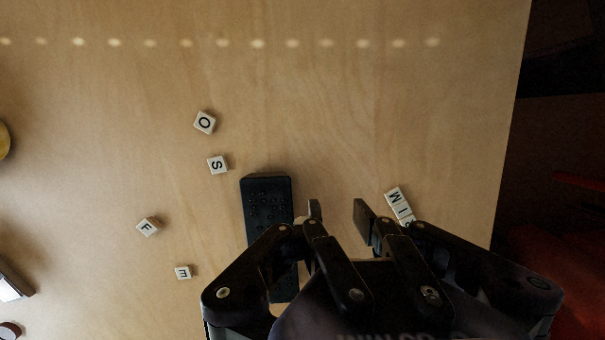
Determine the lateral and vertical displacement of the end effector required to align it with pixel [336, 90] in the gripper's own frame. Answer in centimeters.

0.9 cm right, 10.3 cm up

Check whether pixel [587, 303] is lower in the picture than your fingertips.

yes

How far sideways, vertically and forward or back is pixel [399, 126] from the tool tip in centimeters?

7.9 cm right, 6.7 cm up, 6.1 cm forward

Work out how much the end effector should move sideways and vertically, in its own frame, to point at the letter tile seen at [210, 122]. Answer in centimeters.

12.1 cm left, 7.1 cm up

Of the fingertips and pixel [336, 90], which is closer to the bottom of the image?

the fingertips

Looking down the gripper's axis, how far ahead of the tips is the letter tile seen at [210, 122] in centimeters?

6.0 cm

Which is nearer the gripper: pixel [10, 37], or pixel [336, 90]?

pixel [336, 90]

